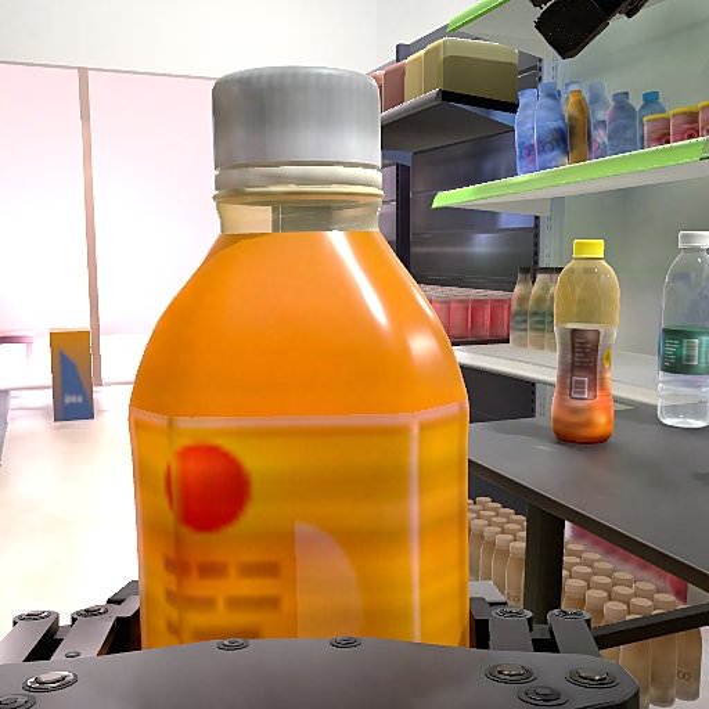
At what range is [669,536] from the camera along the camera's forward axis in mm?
569

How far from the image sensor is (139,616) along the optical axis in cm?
14.5

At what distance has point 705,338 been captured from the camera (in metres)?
0.899

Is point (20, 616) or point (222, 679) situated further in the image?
point (20, 616)

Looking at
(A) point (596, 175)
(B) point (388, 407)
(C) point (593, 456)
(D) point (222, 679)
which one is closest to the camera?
(D) point (222, 679)

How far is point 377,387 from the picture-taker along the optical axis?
12.8cm

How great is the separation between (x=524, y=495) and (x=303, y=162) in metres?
0.605

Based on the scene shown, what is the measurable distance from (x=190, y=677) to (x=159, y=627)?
0.129 feet

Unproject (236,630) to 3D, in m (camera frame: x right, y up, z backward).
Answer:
(-0.020, -0.047, -0.132)

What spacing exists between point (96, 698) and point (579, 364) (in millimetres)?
781

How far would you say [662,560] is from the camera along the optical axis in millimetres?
541

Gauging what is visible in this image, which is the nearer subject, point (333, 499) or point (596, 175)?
point (333, 499)

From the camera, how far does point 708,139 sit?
46.81 inches

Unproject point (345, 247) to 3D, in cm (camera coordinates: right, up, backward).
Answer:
(-0.2, 1.9, -13.8)

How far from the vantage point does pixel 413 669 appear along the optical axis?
10.3cm

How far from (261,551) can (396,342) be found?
4.2cm

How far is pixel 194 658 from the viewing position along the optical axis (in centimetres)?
10.9

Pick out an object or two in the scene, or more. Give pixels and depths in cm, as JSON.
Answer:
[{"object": "yellow capped drink bottle", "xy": [583, 356], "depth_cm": 82.5}, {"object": "white capped juice bottle", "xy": [312, 330], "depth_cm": 13.0}]
